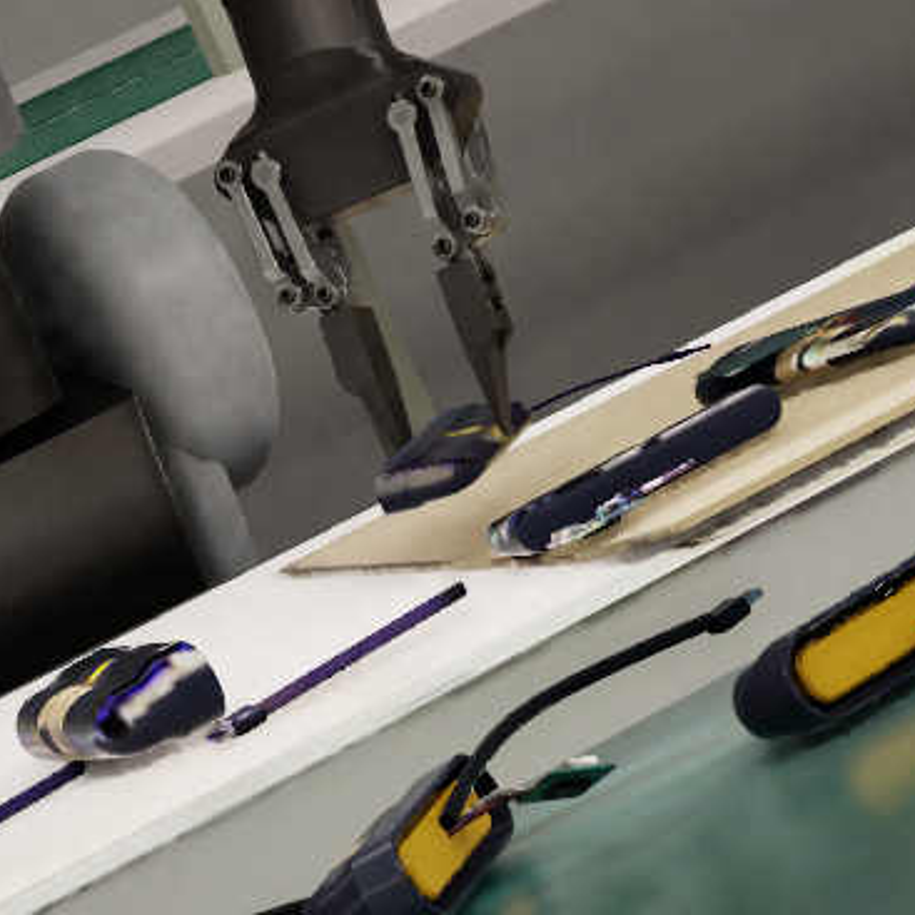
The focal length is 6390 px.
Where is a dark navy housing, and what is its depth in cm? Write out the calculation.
Location: (866, 664)
Edges: (854, 591), (909, 678)
Span in the image = √((909 − 854)² + (678 − 591)²) = 103 px
Physical span ≈ 2.8 cm
Depth = focal length × physical span / span in the image = 6390 × 2.8 / 103 = 173.7 cm
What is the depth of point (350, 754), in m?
1.86
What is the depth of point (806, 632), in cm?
177.4
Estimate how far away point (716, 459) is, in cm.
207.1
